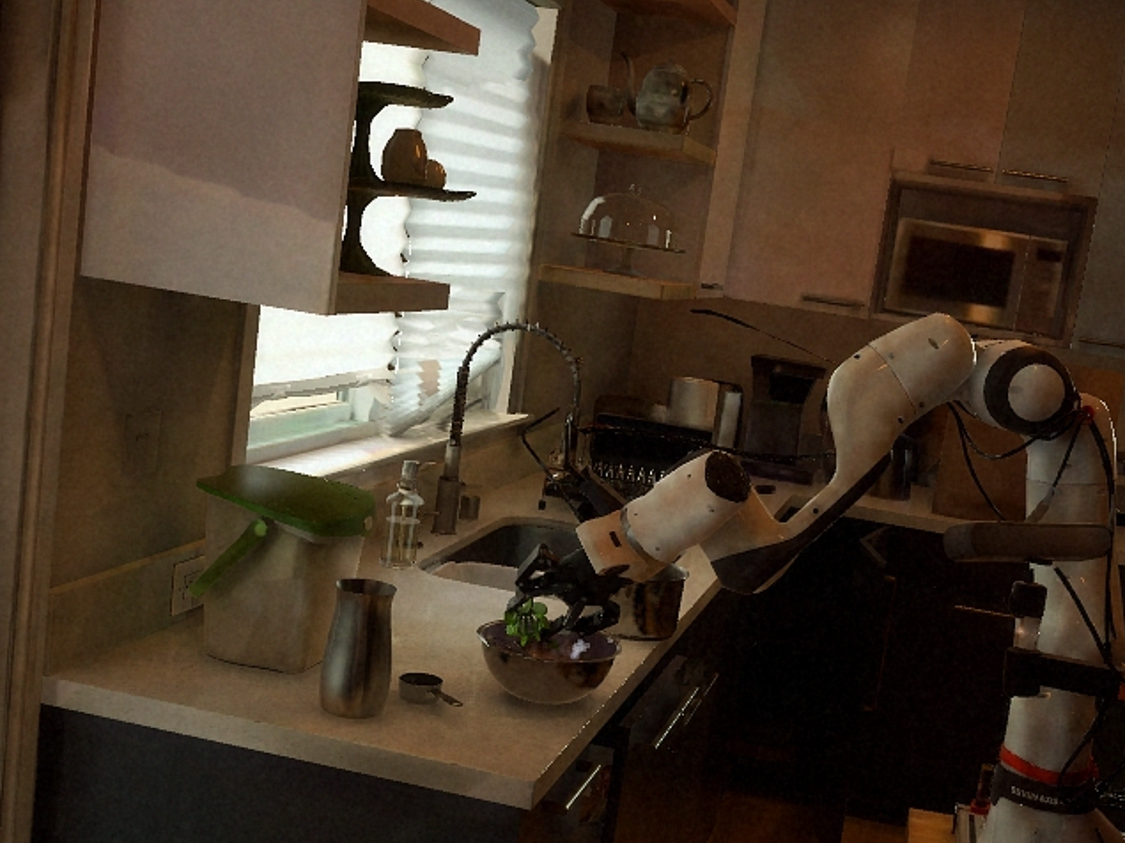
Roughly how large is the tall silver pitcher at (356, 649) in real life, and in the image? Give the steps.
Actual size ~ 17.4 cm
Edges: (352, 718), (361, 579)
Size in pixels = sqrt((361 - 352)**2 + (718 - 579)**2) = 139 px
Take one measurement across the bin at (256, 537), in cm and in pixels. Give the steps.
Actual size ~ 28.4 cm
Edges: (254, 667), (291, 471)
Size in pixels = sqrt((291 - 254)**2 + (667 - 471)**2) = 199 px
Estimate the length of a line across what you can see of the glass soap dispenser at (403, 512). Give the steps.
Actual size ~ 19.3 cm
Edges: (393, 568), (414, 460)
Size in pixels = sqrt((414 - 393)**2 + (568 - 460)**2) = 110 px
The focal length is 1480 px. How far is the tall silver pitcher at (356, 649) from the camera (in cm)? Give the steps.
Distance from the camera = focal length * actual size / size in pixels = 1480 * 17.4 / 139 = 185.3 cm
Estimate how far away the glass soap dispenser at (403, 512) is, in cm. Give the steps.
Distance from the camera = focal length * actual size / size in pixels = 1480 * 19.3 / 110 = 259.7 cm
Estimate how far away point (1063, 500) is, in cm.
182.8
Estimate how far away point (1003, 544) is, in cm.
123.9
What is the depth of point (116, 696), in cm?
180.4
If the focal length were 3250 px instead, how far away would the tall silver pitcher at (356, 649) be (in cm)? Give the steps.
Distance from the camera = focal length * actual size / size in pixels = 3250 * 17.4 / 139 = 406.8 cm
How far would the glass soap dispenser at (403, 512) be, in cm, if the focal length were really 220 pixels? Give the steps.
Distance from the camera = focal length * actual size / size in pixels = 220 * 19.3 / 110 = 38.6 cm
